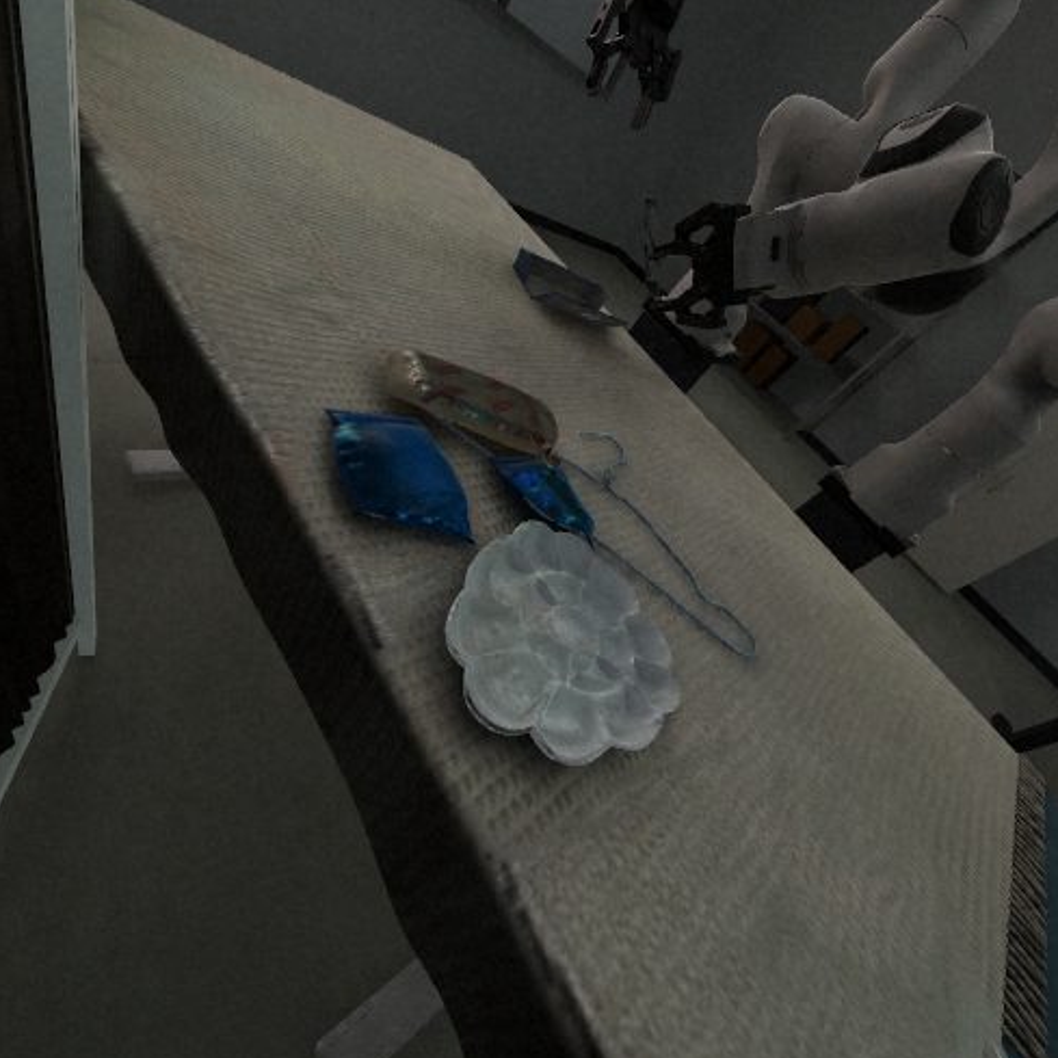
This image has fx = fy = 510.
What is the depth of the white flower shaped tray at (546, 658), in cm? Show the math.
Physical span ≈ 14.5 cm
Edges: (486, 547), (612, 746)
Apparent span = √((612 − 486)² + (746 − 547)²) = 236 px
Distance from the camera = focal length × physical span / apparent span = 510 × 14.5 / 236 = 31.3 cm
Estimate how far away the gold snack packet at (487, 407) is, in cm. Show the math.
Physical span ≈ 15.9 cm
Edges: (385, 359), (557, 440)
Apparent span = √((557 − 385)² + (440 − 359)²) = 190 px
Distance from the camera = focal length × physical span / apparent span = 510 × 15.9 / 190 = 42.7 cm
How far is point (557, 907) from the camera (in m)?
0.242
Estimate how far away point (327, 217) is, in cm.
58.6
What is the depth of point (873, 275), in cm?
46.8
